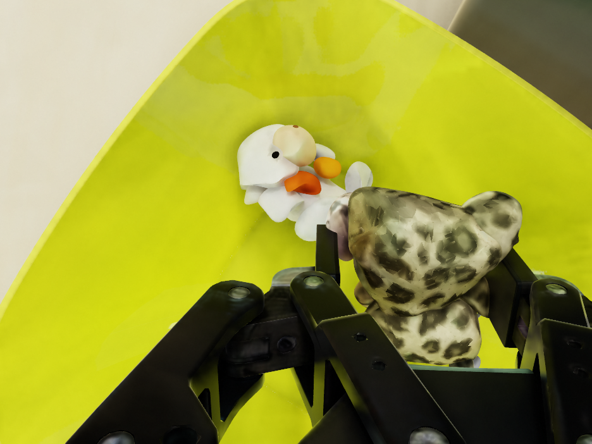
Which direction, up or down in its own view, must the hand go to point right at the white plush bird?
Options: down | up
up

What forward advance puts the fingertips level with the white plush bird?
2.7 cm.

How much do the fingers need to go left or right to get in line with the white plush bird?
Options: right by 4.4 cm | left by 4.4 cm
left by 4.4 cm

